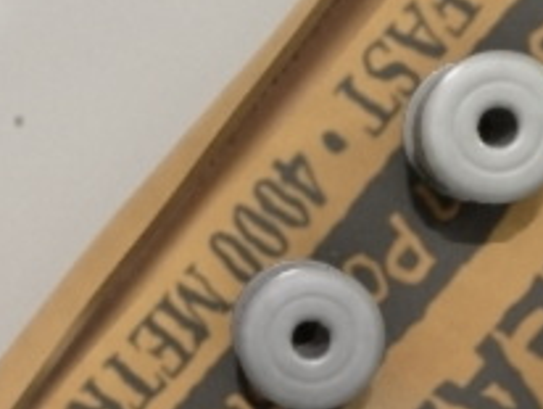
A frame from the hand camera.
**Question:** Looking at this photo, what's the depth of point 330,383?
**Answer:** about 148 mm

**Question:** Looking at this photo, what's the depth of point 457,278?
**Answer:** about 162 mm

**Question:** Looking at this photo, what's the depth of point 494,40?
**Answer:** about 163 mm

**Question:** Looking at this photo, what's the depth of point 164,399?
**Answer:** about 157 mm

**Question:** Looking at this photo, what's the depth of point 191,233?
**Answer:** about 158 mm

